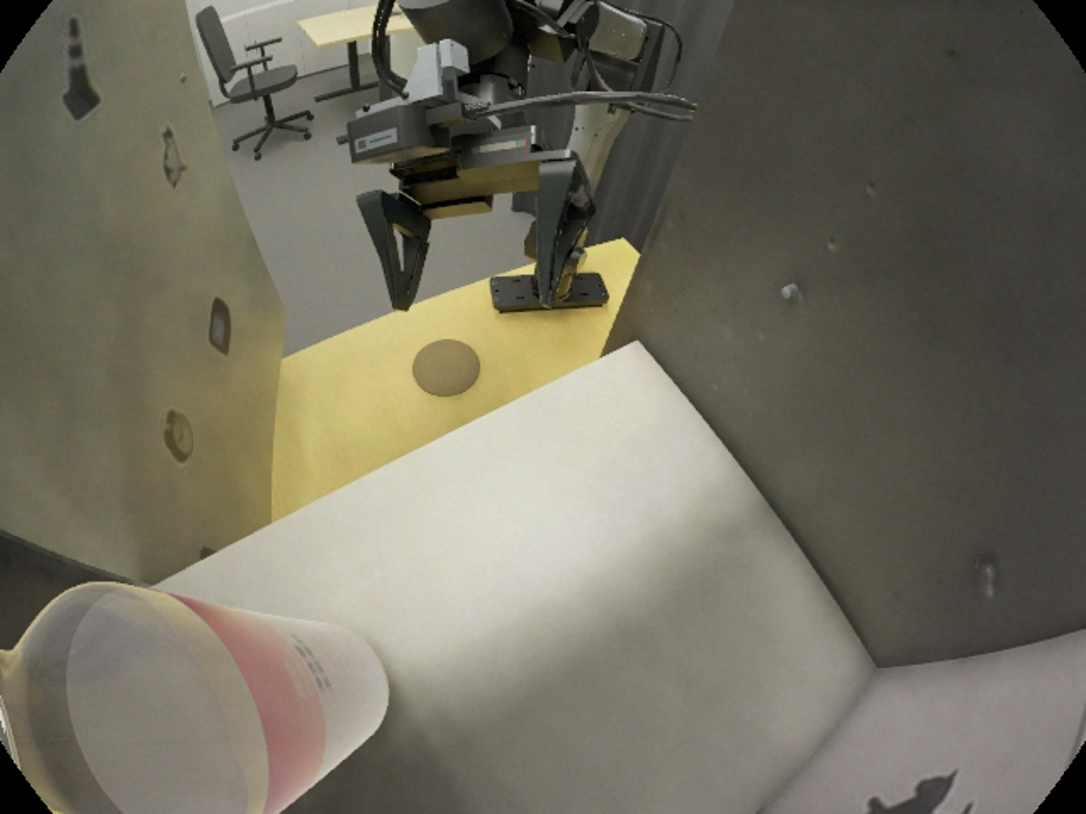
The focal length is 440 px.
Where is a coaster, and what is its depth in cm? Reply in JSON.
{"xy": [430, 368], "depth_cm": 63.5}
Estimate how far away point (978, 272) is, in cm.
9.1
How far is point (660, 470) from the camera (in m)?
0.239
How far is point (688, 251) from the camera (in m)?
0.211
